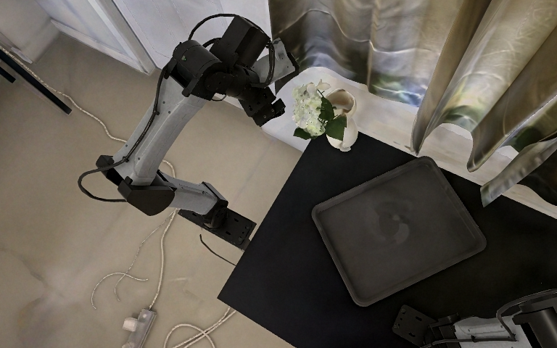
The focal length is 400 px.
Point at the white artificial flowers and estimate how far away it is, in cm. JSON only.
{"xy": [310, 116], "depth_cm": 85.9}
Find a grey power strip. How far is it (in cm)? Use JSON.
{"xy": [138, 329], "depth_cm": 168.7}
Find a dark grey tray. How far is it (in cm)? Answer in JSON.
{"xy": [376, 257], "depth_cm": 101.1}
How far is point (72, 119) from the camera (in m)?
2.155
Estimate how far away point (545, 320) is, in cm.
56.0
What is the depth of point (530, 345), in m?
0.596
